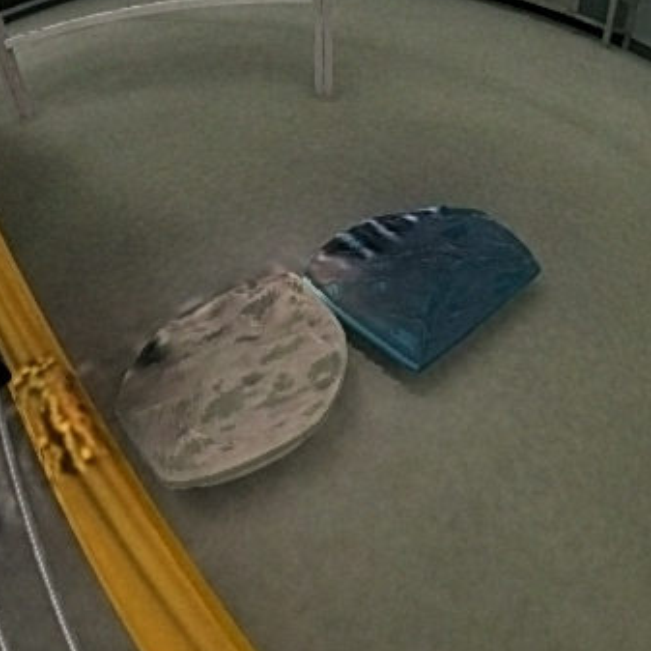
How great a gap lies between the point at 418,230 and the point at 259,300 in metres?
0.152

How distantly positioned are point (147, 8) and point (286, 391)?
24.89 inches

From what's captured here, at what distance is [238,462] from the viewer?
0.197 meters

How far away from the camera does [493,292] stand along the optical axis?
30.7cm

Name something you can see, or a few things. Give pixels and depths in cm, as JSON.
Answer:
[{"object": "grey cushion", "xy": [221, 377], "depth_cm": 20.9}, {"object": "blue slab", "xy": [425, 308], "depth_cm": 28.7}]

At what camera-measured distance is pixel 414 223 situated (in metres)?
0.345

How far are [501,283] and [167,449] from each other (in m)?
0.241

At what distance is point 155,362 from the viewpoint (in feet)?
0.747

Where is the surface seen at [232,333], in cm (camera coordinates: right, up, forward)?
(-4.7, -0.4, 23.4)

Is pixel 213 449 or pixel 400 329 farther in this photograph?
pixel 400 329

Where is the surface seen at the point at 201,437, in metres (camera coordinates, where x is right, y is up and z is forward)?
(-0.054, -0.049, 0.196)

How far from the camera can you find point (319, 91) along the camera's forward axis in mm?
635

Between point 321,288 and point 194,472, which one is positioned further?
point 321,288

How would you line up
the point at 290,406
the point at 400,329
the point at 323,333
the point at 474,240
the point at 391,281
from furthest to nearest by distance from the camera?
the point at 474,240 → the point at 391,281 → the point at 400,329 → the point at 323,333 → the point at 290,406

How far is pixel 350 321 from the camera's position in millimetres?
284

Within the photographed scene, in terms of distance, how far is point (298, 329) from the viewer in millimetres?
250

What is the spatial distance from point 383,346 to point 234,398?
10.1cm

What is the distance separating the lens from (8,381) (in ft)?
0.850
